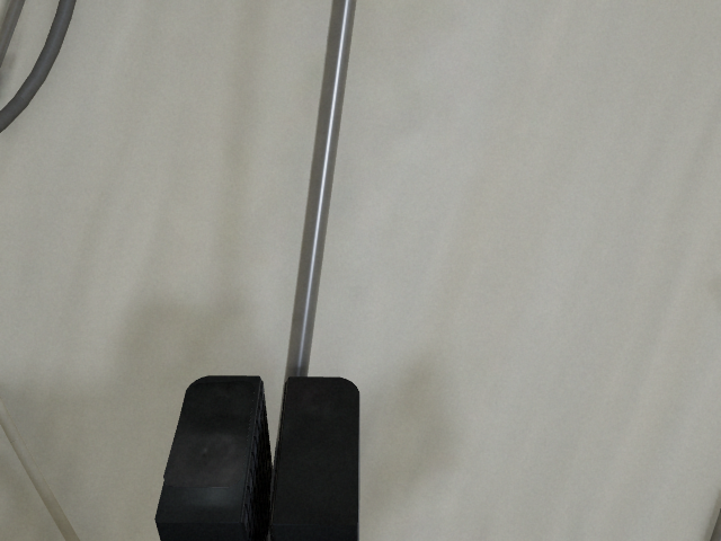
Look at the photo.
Prompt: Tell me how far into the scene the spot at <354, 484> sits, measured from the camera. (Unit: millimetres)
Response: 74 millimeters

Prompt: Which of the spot at <339, 512> and the pale wire at <56, 510> is at the front, depth-wise?
Response: The spot at <339, 512>

Prompt: Camera distance of the thin silver metal rod at <329, 140>? (Unit: millimetres)
Response: 85 millimeters

Prompt: How much distance separates the camera from the spot at <255, 407>? (Unit: millimetres)
Response: 82 millimeters

Prompt: Looking at this photo, what's the depth of the spot at <329, 520>? (Unit: millimetres)
Response: 71 millimeters

Prompt: How far into the scene is the spot at <297, 460>, counting from the camera? (Unit: millimetres)
Response: 76 millimeters

Prompt: If I drew a straight line from the pale wire at <56, 510> to the thin silver metal rod at <329, 140>, how long would it be? (Unit: millimetres)
Response: 82 millimeters

